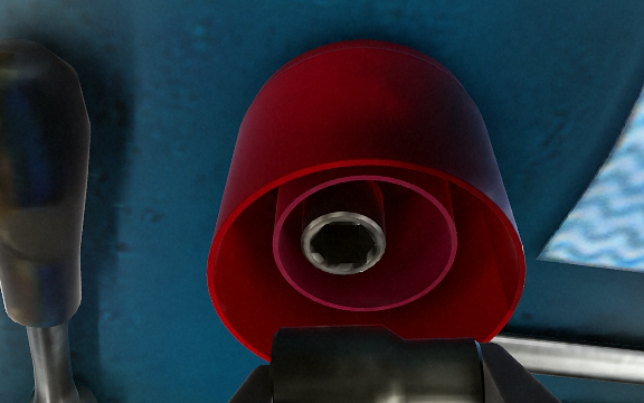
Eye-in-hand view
Okay, the silver combination wrench at (613,363) versus the dark handled ratchet at (37,255): which one's closer to the camera? Format: JSON Answer: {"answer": "dark handled ratchet"}
distance from camera to the point at (595,115) (inches)? Format: JSON Answer: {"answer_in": 6.3}
Let me know the depth of the point at (267,56). [inches] Format: JSON Answer: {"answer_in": 6.0}
What depth does the camera see the point at (122,116) at (inches)? Format: JSON Answer: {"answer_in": 6.4}
Along the optical axis, what's the offset from the point at (334,204) to the point at (202,160) (inches)? Format: JSON Answer: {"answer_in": 1.1}
Find the distance between the point at (561,84) and the camera. [inches] Format: JSON Answer: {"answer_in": 6.1}
Distance from the silver combination wrench at (613,363) to the dark handled ratchet at (37,255) (inches)? Format: JSON Answer: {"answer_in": 6.0}
If I drew a straight line from the point at (302,64) to the point at (267,56), how long would it be (inches)? Format: JSON Answer: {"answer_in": 0.5}
